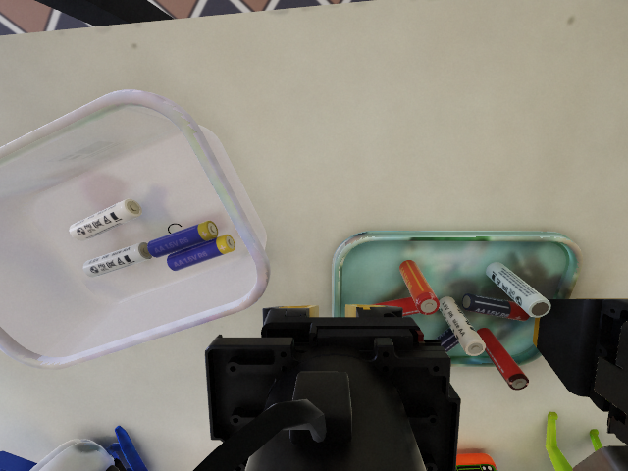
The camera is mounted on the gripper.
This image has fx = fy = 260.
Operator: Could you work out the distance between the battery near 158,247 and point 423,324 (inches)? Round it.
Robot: 8 inches
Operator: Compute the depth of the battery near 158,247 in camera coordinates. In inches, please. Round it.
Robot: 8 inches
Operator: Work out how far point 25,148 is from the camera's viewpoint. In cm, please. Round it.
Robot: 13 centimetres
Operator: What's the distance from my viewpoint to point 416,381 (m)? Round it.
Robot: 0.11 metres
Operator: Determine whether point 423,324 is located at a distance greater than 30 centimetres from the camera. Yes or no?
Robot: no
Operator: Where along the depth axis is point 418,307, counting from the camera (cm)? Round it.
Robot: 15 centimetres
